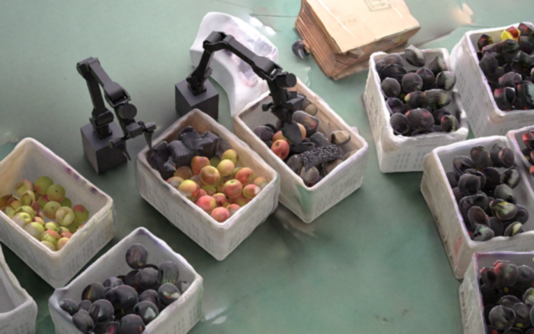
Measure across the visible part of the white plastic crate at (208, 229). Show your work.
Real span ≈ 54.4 cm
Opposite edges: (158, 137), (256, 227)
Span in pixels = √((256 − 158)² + (227 − 137)²) = 133 px
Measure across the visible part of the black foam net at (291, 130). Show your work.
Real span ≈ 11.6 cm
Opposite edges: (281, 120), (301, 140)
Span in pixels = √((301 − 281)² + (140 − 120)²) = 28 px
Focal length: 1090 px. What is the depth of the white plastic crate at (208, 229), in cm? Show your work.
Distance = focal length × real span / span in pixels = 1090 × 54.4 / 133 = 445.8 cm
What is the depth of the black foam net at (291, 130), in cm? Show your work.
Distance = focal length × real span / span in pixels = 1090 × 11.6 / 28 = 451.6 cm
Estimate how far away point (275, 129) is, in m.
4.711
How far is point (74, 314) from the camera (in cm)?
401.2
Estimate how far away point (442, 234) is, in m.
4.619
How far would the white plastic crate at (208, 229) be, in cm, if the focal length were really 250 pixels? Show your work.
Distance = focal length × real span / span in pixels = 250 × 54.4 / 133 = 102.3 cm
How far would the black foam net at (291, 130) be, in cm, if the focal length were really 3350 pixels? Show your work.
Distance = focal length × real span / span in pixels = 3350 × 11.6 / 28 = 1387.9 cm
